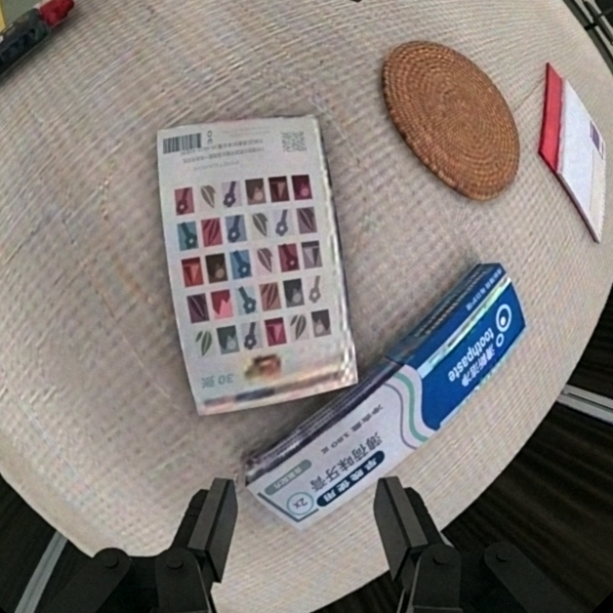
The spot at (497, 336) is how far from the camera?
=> 183 mm
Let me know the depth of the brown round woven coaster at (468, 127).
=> 192 mm
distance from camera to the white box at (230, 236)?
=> 153 mm
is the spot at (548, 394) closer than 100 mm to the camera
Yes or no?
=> No
